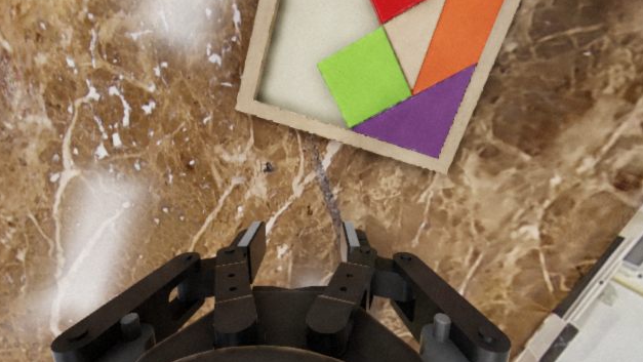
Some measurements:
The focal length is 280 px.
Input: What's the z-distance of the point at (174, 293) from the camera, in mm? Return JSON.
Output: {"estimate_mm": 242}
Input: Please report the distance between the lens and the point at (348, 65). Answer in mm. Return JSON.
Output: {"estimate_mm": 185}
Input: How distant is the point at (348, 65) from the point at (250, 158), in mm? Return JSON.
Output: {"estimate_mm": 98}
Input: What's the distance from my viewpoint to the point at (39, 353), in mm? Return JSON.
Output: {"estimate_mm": 256}
